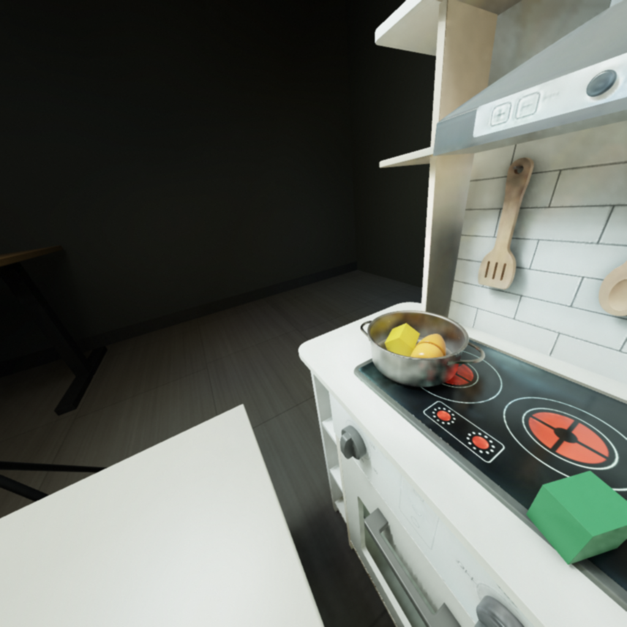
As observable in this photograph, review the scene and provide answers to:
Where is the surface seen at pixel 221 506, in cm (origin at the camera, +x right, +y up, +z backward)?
(-12.3, -25.9, -30.8)

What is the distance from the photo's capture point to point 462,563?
0.20 metres

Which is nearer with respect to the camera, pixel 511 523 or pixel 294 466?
pixel 511 523

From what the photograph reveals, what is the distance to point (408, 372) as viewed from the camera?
273mm

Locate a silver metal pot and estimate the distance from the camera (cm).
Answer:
(444,372), 26.9 cm

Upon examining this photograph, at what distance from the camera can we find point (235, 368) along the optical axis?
4.200 feet

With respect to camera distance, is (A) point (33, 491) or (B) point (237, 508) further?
(A) point (33, 491)

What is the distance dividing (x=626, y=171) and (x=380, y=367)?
0.30 metres

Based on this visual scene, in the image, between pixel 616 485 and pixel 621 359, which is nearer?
pixel 616 485

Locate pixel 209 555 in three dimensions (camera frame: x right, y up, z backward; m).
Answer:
(-0.121, -0.280, -0.266)

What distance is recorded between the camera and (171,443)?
40.6 centimetres

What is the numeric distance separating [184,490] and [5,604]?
0.595 ft

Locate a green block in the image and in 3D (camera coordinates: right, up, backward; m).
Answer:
(564, 513), at (0.154, -0.123, -0.141)

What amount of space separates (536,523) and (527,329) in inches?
9.88

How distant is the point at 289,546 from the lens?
26.4 centimetres

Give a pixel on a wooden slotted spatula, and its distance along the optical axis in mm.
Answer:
(495, 275), 318 mm

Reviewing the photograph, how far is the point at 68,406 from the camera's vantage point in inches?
44.42

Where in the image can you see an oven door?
[378,525]

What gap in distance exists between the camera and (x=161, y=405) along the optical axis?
1097mm

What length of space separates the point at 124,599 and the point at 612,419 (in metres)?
0.53

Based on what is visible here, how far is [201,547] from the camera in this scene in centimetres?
27.3
